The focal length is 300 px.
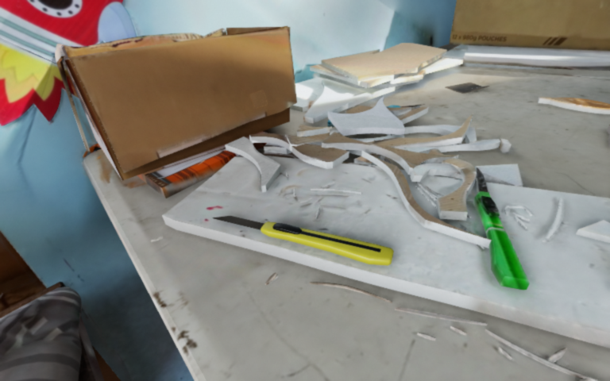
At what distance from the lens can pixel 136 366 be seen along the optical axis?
733mm

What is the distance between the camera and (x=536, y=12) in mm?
793

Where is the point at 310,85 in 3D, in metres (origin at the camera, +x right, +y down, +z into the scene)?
(0.015, -0.267, 0.756)

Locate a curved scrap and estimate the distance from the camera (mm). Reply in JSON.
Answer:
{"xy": [420, 212], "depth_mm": 283}

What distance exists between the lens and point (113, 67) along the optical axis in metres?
0.32

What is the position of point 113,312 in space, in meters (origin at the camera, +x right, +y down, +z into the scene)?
(-0.421, 0.268, 0.655)

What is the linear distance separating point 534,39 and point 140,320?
1.25 m

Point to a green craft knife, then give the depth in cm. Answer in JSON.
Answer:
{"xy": [500, 254], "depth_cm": 23.1}

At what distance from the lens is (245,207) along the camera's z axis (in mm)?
326

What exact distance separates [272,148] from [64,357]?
0.36 m

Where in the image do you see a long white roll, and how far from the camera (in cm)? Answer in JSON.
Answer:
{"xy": [572, 63], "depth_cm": 67.5}

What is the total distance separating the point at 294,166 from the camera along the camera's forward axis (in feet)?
1.30

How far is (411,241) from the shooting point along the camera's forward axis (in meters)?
0.27

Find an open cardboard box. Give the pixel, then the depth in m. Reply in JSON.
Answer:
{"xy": [172, 108], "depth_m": 0.376}

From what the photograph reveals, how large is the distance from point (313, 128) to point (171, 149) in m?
0.23

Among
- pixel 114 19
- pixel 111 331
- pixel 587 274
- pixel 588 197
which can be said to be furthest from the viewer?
pixel 111 331

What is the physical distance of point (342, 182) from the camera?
35.4 cm

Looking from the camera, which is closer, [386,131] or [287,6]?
[386,131]

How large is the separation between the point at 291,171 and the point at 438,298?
0.742 ft

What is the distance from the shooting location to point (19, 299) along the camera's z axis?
2.105 feet

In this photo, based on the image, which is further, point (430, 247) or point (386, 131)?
point (386, 131)
